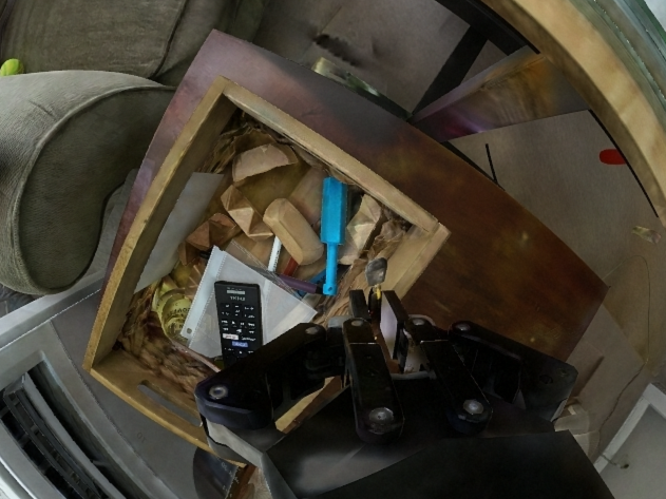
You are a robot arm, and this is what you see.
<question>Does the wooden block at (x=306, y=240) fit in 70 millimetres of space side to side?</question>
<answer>yep</answer>
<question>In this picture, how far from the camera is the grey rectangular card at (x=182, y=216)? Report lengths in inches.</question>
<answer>approximately 10.5 inches</answer>
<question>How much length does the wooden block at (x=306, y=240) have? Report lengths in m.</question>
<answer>approximately 0.070 metres</answer>
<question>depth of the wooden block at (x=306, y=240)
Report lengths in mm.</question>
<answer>approximately 297 millimetres</answer>
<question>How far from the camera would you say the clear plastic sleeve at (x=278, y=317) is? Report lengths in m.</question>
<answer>approximately 0.299 metres</answer>
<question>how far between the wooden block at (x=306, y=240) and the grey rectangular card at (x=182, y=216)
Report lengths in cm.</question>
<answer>approximately 11.7 centimetres</answer>
